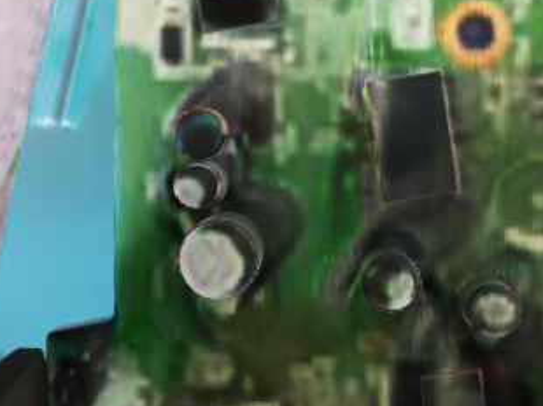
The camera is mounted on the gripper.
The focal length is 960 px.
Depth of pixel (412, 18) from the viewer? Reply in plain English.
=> Looks like 110 mm.
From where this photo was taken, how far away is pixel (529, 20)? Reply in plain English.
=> 109 mm from the camera.
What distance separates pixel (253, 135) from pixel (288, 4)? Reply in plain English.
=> Just about 16 mm.
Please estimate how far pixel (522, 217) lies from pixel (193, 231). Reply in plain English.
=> 39 mm or so.
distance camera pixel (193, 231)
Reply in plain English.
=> Somewhere near 101 mm.
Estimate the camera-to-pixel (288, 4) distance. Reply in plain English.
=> I'd say 110 mm.
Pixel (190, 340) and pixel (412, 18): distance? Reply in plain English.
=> Straight line: 46 mm.
